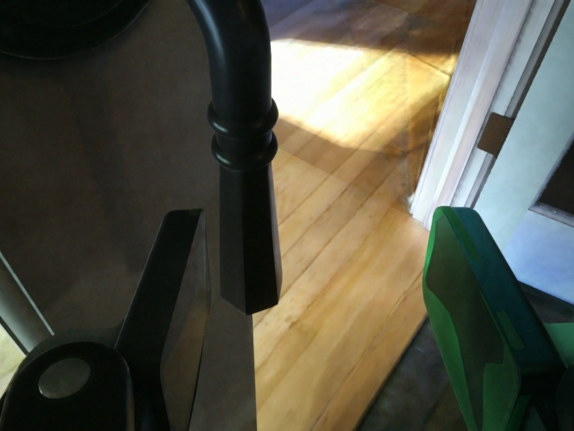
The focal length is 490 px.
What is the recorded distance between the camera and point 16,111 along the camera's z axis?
122mm

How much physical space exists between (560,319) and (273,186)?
1196 mm

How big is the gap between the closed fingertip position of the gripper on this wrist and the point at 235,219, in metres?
0.03

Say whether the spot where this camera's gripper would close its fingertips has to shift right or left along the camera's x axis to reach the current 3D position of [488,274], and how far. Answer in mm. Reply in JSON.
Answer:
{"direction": "right", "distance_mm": 23}

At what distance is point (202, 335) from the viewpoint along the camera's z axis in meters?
0.09

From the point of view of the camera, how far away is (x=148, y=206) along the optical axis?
18.3 cm

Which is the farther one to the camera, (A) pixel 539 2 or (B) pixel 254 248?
(A) pixel 539 2

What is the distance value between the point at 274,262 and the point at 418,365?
0.98 m

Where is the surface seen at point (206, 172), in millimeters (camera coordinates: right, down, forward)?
(-33, -18, 202)

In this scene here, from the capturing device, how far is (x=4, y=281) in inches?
5.85

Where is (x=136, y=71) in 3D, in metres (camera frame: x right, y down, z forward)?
(-0.045, -0.043, 0.147)

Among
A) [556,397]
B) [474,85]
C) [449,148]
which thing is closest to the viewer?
[556,397]

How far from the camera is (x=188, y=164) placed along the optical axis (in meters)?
0.19

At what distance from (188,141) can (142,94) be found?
0.03m

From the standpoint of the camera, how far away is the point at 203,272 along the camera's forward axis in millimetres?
87

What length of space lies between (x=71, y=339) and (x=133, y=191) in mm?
114

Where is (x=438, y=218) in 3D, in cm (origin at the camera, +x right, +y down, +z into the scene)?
(2.6, 0.1, 8.6)

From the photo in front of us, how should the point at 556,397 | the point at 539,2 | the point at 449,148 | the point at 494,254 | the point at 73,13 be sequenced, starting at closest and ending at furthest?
the point at 556,397, the point at 494,254, the point at 73,13, the point at 539,2, the point at 449,148

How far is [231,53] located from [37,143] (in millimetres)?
72

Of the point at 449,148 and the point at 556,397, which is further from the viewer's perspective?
the point at 449,148

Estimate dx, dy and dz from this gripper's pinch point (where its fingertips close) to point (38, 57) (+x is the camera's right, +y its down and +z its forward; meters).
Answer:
(-0.063, -0.042, 0.019)

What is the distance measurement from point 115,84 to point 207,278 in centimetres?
7.9

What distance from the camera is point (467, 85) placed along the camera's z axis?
95.9cm

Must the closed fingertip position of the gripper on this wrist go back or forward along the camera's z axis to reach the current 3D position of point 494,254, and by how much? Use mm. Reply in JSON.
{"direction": "back", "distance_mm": 21}

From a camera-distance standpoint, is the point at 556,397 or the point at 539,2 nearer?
the point at 556,397

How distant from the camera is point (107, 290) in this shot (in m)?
0.19

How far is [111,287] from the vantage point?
188mm
